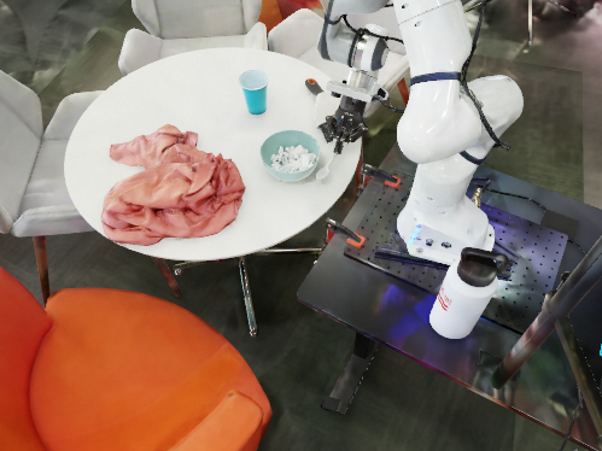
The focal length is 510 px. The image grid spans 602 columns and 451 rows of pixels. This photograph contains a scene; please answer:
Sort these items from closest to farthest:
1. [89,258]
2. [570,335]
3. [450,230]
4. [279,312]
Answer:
1. [570,335]
2. [450,230]
3. [279,312]
4. [89,258]

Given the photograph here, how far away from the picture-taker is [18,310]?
1.447m

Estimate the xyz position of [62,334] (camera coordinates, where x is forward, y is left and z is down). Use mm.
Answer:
(1555, 726, 332)

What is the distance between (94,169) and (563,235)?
1295 mm

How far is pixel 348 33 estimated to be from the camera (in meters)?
1.302

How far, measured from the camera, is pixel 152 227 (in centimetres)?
132.7

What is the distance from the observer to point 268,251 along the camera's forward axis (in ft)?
7.016

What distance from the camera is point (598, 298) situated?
44.83 inches

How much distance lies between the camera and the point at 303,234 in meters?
2.273

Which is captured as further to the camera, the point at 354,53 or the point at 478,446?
the point at 478,446

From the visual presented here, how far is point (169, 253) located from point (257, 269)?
0.857m

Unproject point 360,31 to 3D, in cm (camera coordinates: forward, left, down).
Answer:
(130.1, -15.1, -49.3)

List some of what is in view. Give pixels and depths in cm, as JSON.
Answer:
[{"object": "blue cup", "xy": [255, 103], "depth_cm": 159.5}, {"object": "crumpled cloth", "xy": [153, 201], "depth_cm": 133.3}, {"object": "white water bottle", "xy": [449, 320], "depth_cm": 102.7}, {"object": "green bowl", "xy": [294, 135], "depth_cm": 151.1}]

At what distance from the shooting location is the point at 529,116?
2686mm

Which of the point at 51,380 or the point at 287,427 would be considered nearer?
the point at 51,380

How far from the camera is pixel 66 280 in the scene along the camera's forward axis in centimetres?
216.3

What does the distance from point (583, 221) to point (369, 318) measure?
0.610 m

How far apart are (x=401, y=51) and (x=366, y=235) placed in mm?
1351
